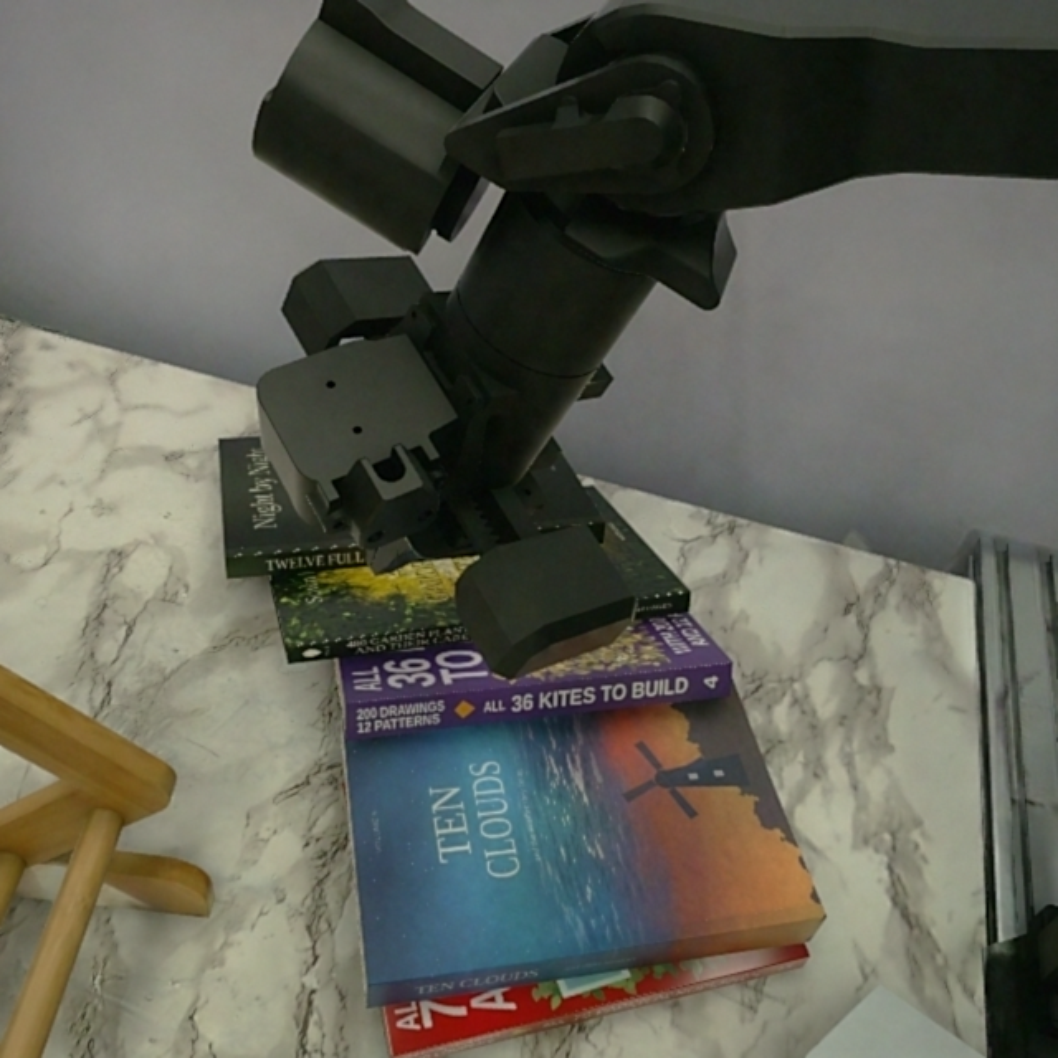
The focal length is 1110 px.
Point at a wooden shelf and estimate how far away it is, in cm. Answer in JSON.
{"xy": [121, 782], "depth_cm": 43.2}
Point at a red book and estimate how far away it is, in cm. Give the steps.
Pixel: (404, 1027)
Edges: (383, 1036), (755, 979)
Apparent size = sqrt((755 - 383)**2 + (1036 - 979)**2) = 376 px
Actual size ~ 17.6 cm
Depth = focal length * actual size / apparent size = 1110 * 17.6 / 376 = 52.0 cm
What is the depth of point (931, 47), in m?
0.27
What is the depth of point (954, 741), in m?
0.64
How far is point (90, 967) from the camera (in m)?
0.49
